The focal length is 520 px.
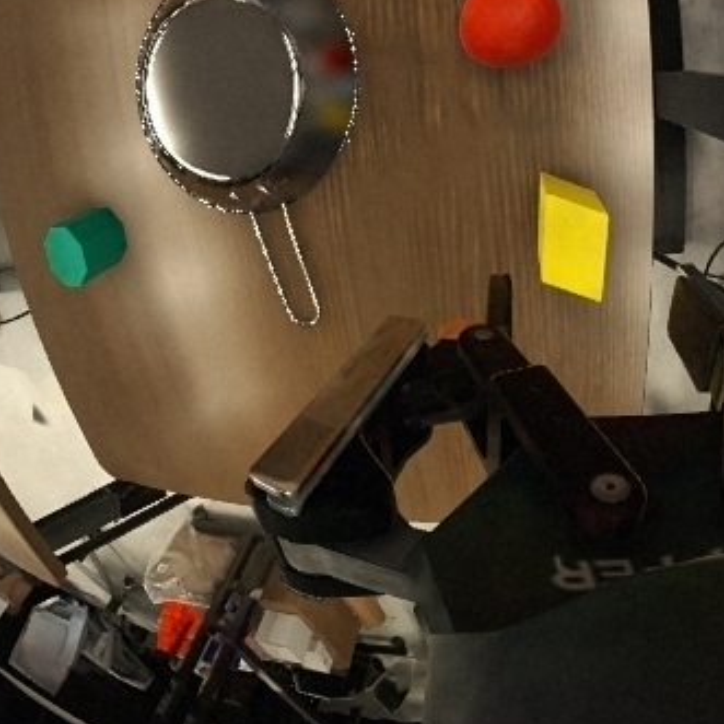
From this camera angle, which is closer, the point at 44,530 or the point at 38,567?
the point at 38,567

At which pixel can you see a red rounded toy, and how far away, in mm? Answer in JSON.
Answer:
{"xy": [528, 20], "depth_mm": 151}

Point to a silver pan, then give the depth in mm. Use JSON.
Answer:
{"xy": [254, 22], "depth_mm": 194}

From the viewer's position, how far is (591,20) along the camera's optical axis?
17.3 centimetres

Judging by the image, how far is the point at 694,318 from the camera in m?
0.12

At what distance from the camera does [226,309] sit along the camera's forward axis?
0.31 m

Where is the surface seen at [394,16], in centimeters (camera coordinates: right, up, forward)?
(0.8, 15.3, 19.7)

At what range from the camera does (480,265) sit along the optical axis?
0.25m

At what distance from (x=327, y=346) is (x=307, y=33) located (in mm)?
170

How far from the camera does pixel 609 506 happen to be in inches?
2.64

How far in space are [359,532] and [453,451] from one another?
0.25 m

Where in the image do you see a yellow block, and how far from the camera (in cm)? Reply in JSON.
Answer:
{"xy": [565, 228], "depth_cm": 19.1}

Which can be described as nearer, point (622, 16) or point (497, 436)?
point (497, 436)

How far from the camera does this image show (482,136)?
0.22 metres

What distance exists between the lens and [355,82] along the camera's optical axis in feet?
0.71

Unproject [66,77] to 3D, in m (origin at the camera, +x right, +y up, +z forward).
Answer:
(-0.199, 0.158, 0.262)

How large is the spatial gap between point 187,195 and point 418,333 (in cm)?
21.4

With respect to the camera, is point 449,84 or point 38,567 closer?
point 449,84

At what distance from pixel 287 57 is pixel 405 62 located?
0.06m

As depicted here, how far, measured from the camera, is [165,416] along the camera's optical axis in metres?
0.38
